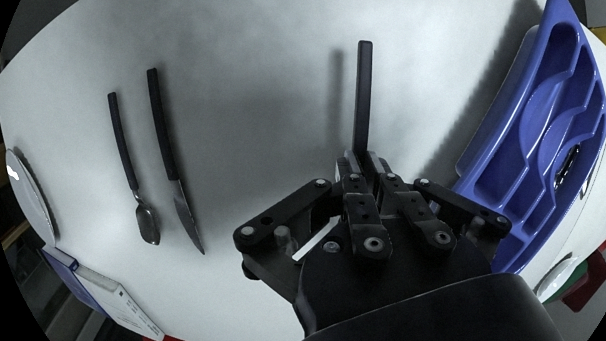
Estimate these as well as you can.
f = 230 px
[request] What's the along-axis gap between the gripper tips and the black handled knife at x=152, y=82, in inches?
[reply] It's 0.9 inches.
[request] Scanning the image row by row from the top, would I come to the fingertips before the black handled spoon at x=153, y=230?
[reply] Yep.
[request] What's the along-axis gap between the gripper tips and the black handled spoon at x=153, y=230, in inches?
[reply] It's 0.6 inches.
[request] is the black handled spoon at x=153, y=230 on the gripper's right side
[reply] nope
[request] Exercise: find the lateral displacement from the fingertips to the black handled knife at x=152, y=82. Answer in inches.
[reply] Probably 7.1 inches left.
